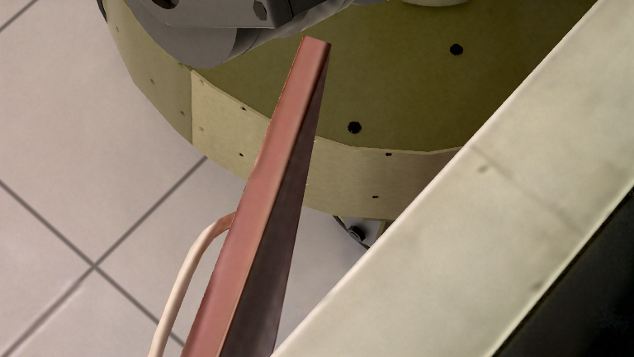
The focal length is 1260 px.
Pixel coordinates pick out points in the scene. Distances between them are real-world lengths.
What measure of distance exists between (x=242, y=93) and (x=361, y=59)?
0.389ft

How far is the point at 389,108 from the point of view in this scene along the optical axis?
3.806ft

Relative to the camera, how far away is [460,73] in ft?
3.874

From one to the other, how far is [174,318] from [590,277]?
0.762ft

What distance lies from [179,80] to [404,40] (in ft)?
0.712

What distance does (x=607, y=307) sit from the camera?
1.981 feet

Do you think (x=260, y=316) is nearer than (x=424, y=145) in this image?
Yes

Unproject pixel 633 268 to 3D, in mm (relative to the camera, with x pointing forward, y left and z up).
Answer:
(613, -155, -44)

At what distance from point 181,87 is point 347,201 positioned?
20.0 cm

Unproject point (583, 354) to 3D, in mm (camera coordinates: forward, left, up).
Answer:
(594, -126, -83)

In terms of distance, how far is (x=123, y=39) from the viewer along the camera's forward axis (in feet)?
4.195

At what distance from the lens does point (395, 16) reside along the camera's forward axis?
1.201 m

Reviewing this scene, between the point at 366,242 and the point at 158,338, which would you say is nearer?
the point at 158,338

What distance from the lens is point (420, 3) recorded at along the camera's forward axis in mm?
1206

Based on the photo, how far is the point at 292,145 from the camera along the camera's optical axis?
2.322 feet

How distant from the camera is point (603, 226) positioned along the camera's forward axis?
2.037ft

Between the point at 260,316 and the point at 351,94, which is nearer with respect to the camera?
the point at 260,316

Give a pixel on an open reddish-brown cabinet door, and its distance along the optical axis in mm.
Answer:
[277, 191], 697 mm
